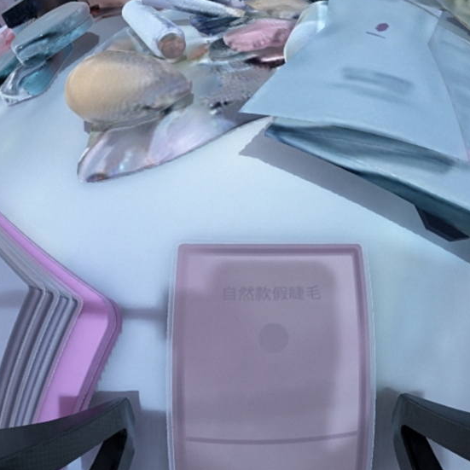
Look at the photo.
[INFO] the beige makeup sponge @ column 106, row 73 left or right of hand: Left
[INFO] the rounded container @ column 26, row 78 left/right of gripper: Left
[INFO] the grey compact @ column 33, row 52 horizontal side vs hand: Left
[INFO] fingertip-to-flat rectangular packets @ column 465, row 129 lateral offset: Right: 9 cm
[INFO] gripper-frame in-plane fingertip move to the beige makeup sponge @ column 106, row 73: Left: 7 cm / up: 14 cm
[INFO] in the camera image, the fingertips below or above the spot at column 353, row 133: Below
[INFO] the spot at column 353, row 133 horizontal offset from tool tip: Right: 4 cm
